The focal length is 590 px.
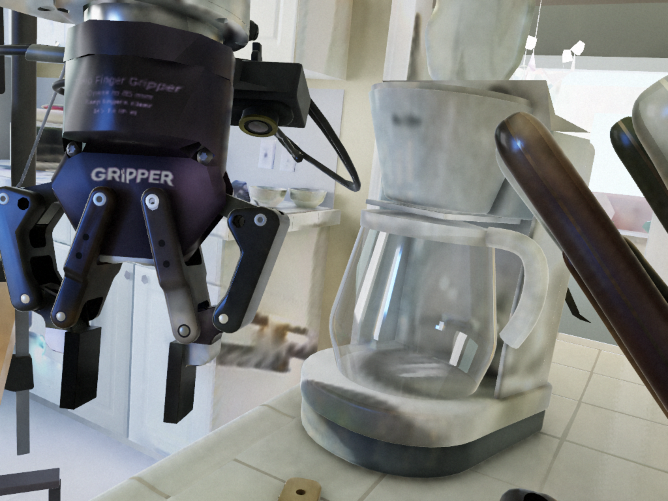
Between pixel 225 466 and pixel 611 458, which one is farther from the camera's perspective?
pixel 611 458

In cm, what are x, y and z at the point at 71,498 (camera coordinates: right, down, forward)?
(-82.2, 77.7, 183.5)

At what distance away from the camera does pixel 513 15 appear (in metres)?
0.566

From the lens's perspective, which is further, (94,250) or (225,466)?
(225,466)

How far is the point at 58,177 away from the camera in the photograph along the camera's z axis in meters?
0.271

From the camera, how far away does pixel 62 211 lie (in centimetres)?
29.2

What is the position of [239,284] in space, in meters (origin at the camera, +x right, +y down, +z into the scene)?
(-0.042, 0.015, 0.260)

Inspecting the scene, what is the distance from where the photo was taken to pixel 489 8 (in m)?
0.596

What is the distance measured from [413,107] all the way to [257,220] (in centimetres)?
22.9

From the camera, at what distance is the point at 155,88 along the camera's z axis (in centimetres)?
24.2

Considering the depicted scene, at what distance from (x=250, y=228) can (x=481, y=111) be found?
0.243 meters

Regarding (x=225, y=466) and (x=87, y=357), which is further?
(x=225, y=466)

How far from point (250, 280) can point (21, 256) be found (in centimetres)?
10.9

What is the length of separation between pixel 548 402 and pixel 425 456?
0.547ft

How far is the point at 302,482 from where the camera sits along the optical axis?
0.430 metres

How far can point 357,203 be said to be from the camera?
215.0 cm

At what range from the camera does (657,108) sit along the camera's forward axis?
0.174 metres

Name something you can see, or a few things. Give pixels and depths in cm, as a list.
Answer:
- coffee jug (436,275): 46.4 cm
- bowl (256,194): 202.0 cm
- dark brown handle (599,261): 21.2 cm
